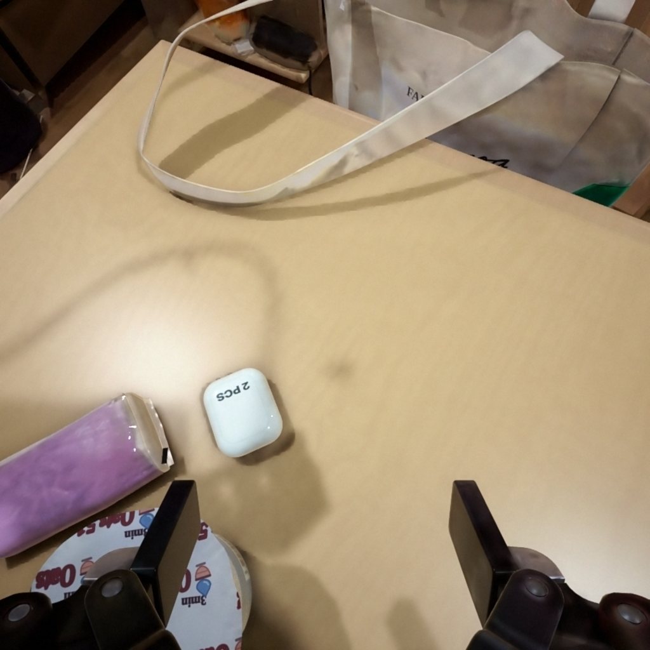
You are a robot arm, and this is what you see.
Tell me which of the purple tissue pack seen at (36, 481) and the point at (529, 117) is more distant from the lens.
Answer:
point at (529, 117)
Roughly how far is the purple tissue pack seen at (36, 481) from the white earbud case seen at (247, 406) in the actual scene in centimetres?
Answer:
13.7
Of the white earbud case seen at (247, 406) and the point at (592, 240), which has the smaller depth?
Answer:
white earbud case seen at (247, 406)
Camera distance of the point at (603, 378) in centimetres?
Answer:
29.4
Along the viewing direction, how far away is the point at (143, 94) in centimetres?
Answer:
42.9
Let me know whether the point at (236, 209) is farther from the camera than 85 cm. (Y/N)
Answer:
N
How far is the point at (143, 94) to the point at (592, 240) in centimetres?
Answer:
42.6
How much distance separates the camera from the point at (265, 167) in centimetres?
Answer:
38.3
